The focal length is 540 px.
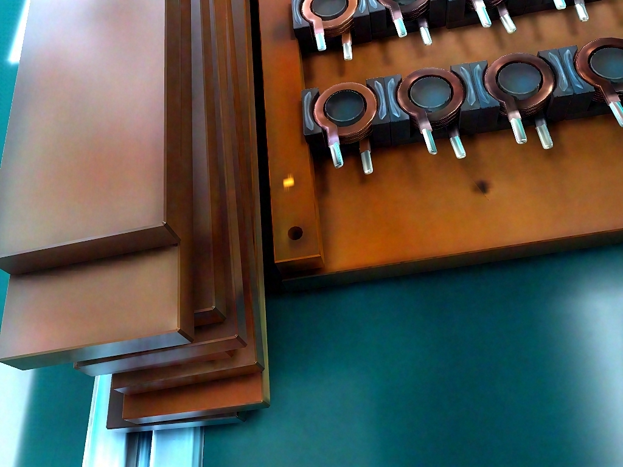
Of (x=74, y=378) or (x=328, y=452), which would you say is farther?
(x=74, y=378)

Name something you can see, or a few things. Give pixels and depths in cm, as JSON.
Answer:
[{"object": "brown board", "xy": [255, 393], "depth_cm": 17.1}, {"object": "inductor core", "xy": [368, 117], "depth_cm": 20.6}]

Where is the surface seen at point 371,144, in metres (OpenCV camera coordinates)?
(0.023, -0.035, 0.213)

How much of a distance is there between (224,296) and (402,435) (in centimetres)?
7.8

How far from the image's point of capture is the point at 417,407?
0.595 feet

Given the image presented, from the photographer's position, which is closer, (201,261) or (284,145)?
(201,261)

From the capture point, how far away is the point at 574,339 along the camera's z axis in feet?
0.60

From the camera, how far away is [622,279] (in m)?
0.19

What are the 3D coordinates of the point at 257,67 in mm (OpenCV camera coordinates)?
(-26, -80, 264)

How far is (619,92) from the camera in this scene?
7.62 inches

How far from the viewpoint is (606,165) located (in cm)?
19.6

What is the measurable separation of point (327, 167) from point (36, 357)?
125 millimetres

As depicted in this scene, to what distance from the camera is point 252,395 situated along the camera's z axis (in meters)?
0.17

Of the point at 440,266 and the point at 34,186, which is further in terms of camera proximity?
the point at 440,266

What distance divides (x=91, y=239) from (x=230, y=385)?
69mm

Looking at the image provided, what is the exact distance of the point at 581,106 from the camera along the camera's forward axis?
0.657 feet

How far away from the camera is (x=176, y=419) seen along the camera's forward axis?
18.2cm

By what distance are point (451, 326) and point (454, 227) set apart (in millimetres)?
35
